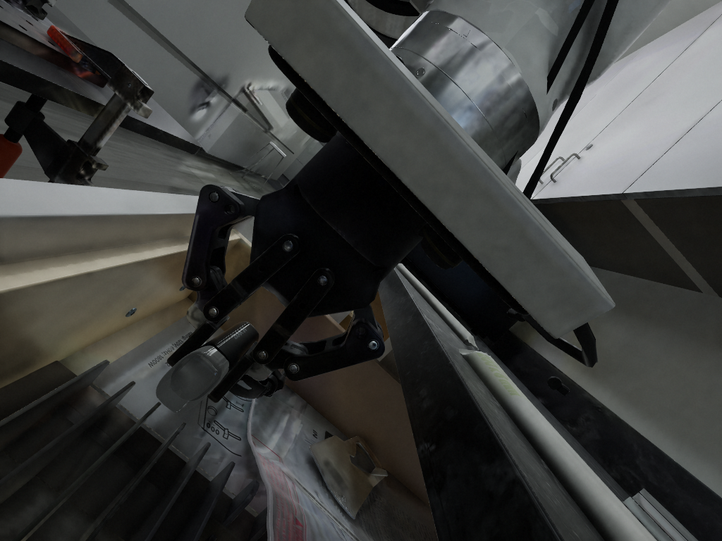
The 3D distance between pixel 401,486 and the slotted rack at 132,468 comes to 28.6 cm.
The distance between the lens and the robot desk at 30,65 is 27.2 cm.
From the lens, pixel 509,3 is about 14.6 cm away.
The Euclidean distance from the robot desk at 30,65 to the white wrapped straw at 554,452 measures 43.9 cm.
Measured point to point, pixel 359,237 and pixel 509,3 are 11.5 cm apart.
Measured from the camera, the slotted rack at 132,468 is 16.6 cm away.
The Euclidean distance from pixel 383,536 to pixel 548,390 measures 84.8 cm.
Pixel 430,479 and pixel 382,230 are 11.0 cm apart.
